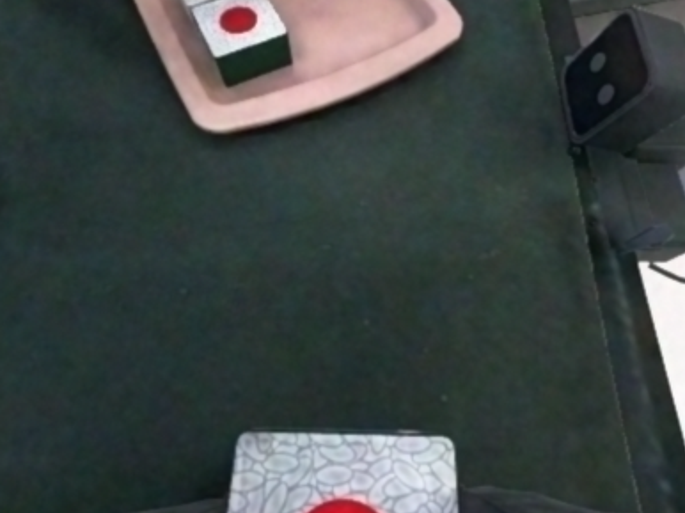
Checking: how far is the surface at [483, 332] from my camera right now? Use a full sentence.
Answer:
Measured from the camera, the surface at [483, 332] is 172 millimeters away.
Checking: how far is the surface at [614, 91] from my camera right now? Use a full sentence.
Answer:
Measured from the camera, the surface at [614, 91] is 166 millimeters away.
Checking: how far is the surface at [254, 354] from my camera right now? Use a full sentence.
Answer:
Measured from the camera, the surface at [254, 354] is 173 millimeters away.
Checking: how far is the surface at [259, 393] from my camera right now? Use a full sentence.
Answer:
Measured from the camera, the surface at [259, 393] is 168 millimeters away.
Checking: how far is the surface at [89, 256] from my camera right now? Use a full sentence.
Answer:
Measured from the camera, the surface at [89, 256] is 187 millimeters away.
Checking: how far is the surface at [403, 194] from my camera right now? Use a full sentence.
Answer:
Measured from the camera, the surface at [403, 194] is 192 millimeters away.
